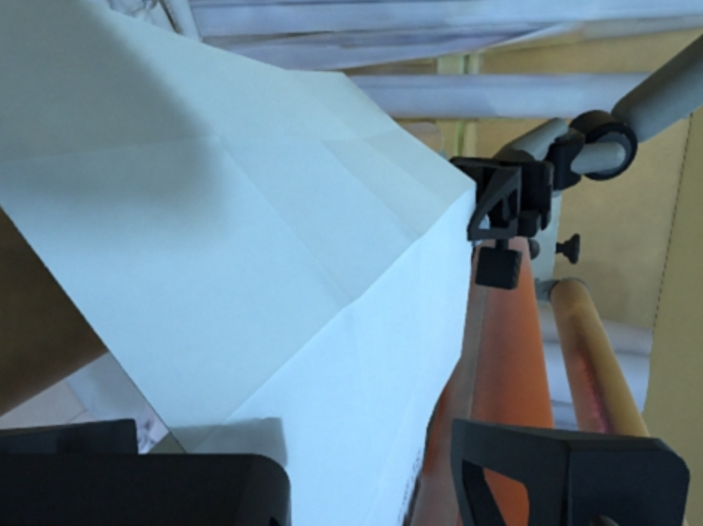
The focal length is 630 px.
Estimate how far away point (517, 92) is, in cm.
158.4
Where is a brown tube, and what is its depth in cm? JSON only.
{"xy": [602, 378], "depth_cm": 95.9}
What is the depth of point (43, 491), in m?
0.092
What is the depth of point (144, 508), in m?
0.086
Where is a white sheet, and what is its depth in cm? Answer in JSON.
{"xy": [138, 155], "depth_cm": 20.1}
